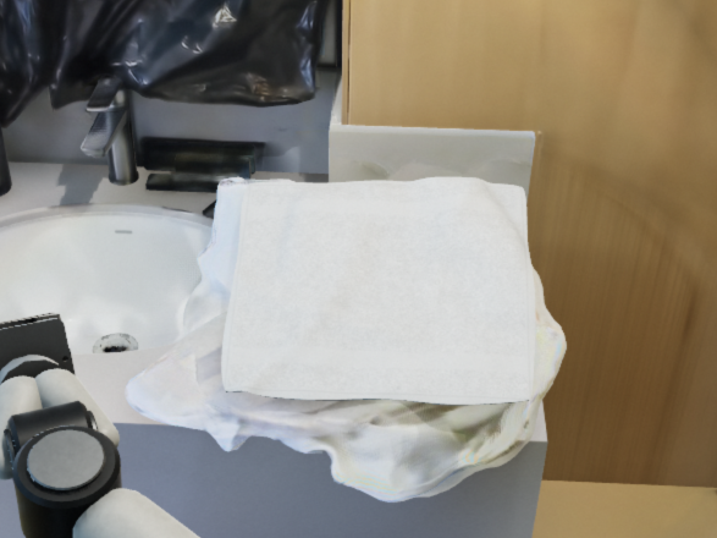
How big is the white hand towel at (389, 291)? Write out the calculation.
Real span ≈ 31.8 cm
Edge pixels: (230, 291), (535, 291)
Span in pixels = 535 − 230 = 305 px
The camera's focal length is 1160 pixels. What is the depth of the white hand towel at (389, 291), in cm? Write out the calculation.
Distance = focal length × real span ÷ span in pixels = 1160 × 31.8 ÷ 305 = 120.9 cm
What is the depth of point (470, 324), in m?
1.19
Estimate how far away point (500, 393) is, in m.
1.15
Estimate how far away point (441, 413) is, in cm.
116.7
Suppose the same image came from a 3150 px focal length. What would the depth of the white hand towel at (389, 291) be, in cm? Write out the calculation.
Distance = focal length × real span ÷ span in pixels = 3150 × 31.8 ÷ 305 = 328.4 cm
